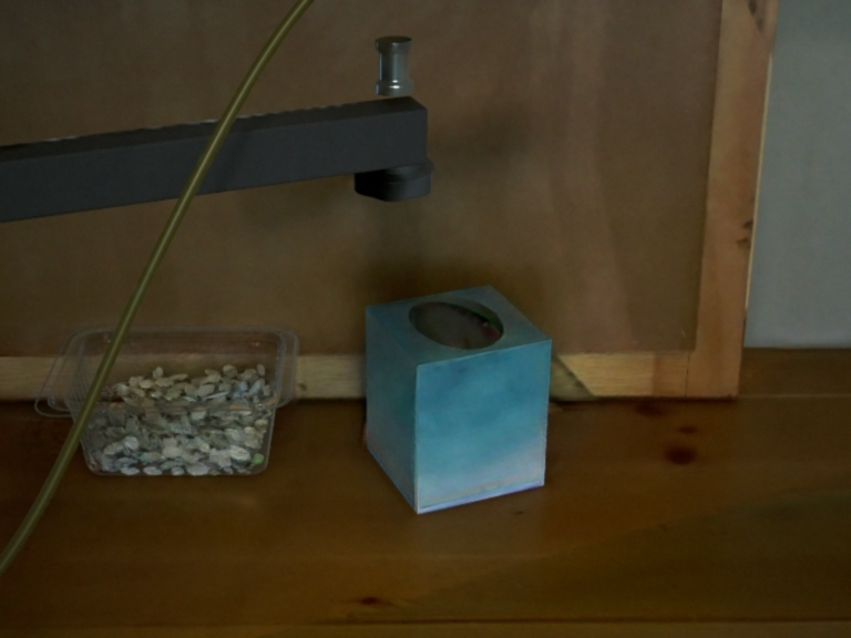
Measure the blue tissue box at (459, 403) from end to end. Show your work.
Real size ~ 17.2 cm
Edges: (458, 290), (460, 503)
Size in the image = sqrt((460 - 458)**2 + (503 - 290)**2) = 213 px
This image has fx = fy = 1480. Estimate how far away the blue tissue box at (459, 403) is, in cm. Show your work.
Distance from the camera = focal length * real size / size in the image = 1480 * 17.2 / 213 = 119.5 cm
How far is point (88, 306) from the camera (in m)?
1.254
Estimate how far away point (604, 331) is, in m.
1.277
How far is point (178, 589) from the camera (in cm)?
105.4
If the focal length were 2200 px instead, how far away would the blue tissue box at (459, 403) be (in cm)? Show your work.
Distance from the camera = focal length * real size / size in the image = 2200 * 17.2 / 213 = 177.7 cm
